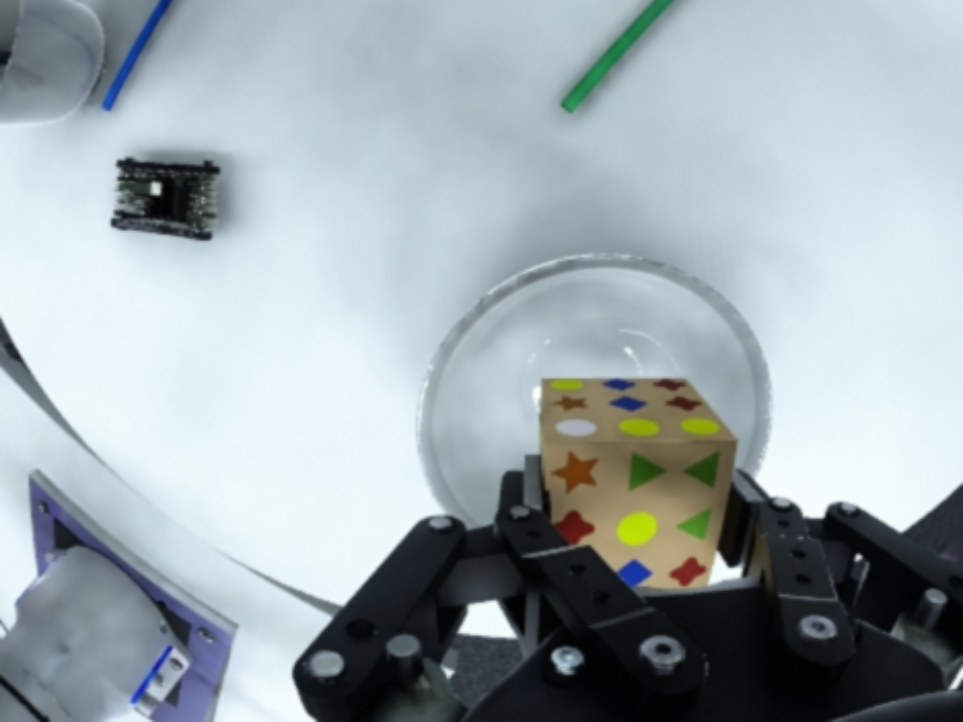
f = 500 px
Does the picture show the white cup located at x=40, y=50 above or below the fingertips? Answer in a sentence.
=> In the picture, the white cup located at x=40, y=50 is above the fingertips.
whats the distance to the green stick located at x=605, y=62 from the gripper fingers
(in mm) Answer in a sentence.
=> The distance separating the green stick located at x=605, y=62 from the fingertips is 201 mm.
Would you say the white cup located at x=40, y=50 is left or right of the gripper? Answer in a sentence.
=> From the hand's current position, the white cup located at x=40, y=50 is to the left.
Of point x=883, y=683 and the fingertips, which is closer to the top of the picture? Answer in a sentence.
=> The fingertips are nearer the top of the picture than point x=883, y=683.
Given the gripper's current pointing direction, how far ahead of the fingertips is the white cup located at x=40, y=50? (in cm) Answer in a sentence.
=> The axial distance from the jaws to the white cup located at x=40, y=50 is 2.7 cm.
